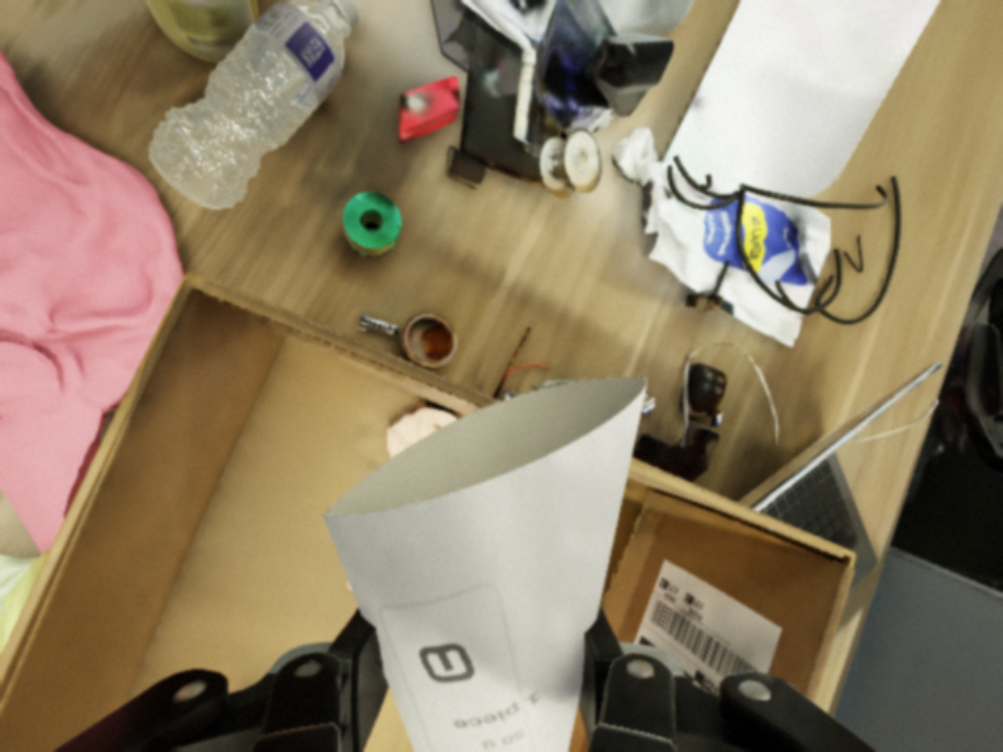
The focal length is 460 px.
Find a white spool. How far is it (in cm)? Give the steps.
Pixel: (577, 160)
Edge pixels: (540, 171), (599, 155)
Apparent size = sqrt((599 - 540)**2 + (171 - 155)**2) = 61 px
Physical size ~ 6.4 cm
Depth = focal length * physical size / apparent size = 460 * 6.4 / 61 = 48.3 cm
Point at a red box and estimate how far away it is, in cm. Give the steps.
Pixel: (416, 107)
Edge pixels: (398, 119), (459, 99)
Apparent size = sqrt((459 - 398)**2 + (119 - 99)**2) = 64 px
Physical size ~ 6.2 cm
Depth = focal length * physical size / apparent size = 460 * 6.2 / 64 = 44.6 cm
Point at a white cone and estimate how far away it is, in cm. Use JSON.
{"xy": [461, 555], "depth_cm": 9.4}
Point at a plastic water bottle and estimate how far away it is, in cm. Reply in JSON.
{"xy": [249, 110], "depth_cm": 34.6}
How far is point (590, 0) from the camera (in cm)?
37.1
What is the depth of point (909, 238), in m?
0.670
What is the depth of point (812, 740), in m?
0.069
